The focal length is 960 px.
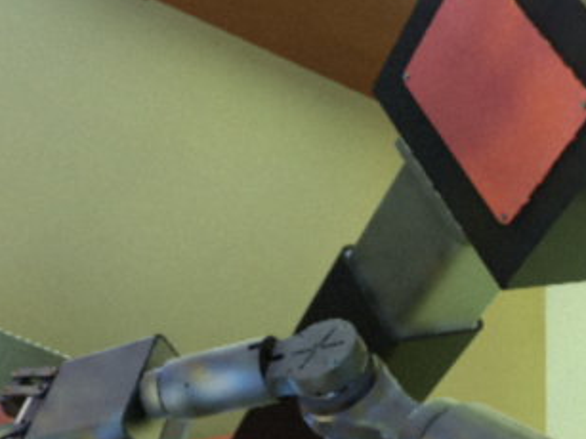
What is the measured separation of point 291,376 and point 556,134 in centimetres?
41.2

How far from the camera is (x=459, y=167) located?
1025 mm

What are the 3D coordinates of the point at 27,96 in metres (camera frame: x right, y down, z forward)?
(-0.658, -0.303, 2.431)

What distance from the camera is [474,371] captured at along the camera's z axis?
7.614ft

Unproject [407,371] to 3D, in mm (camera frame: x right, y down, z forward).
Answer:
(147, 195, 1220)

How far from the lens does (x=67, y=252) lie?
2.11 meters

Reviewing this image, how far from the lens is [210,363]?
662 mm

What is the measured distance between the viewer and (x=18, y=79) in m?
2.46

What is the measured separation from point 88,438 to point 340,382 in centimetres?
19.0

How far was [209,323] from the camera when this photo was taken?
2.12 meters

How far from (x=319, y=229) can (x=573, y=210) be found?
158.7 centimetres

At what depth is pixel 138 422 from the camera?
67.9 cm

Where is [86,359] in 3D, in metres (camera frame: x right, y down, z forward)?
(-0.161, 0.110, 0.749)

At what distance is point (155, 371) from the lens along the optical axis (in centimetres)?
69.7

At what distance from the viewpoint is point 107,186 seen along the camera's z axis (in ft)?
7.57
